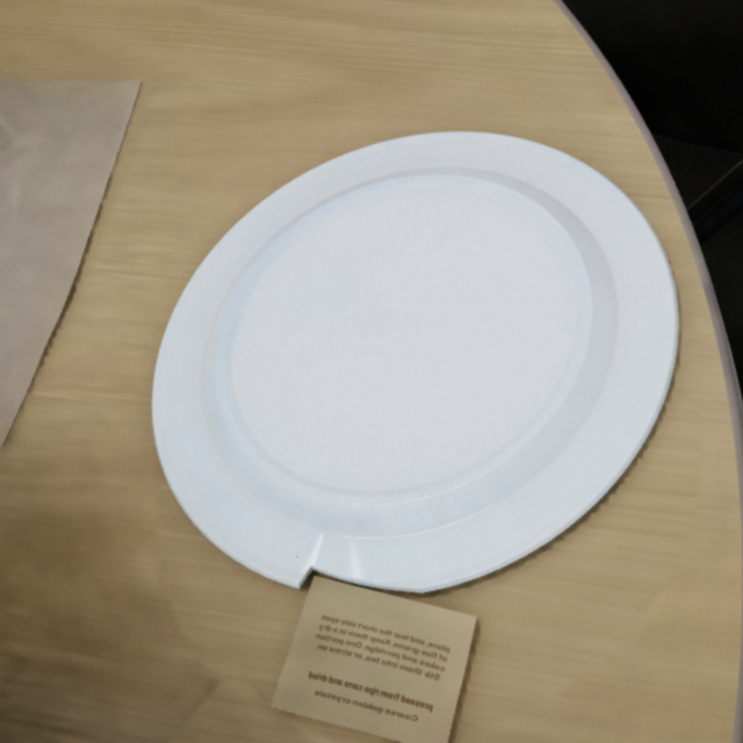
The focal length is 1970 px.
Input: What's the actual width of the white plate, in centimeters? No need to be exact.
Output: roughly 19 cm
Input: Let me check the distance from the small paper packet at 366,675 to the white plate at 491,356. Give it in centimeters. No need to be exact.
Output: roughly 12 cm
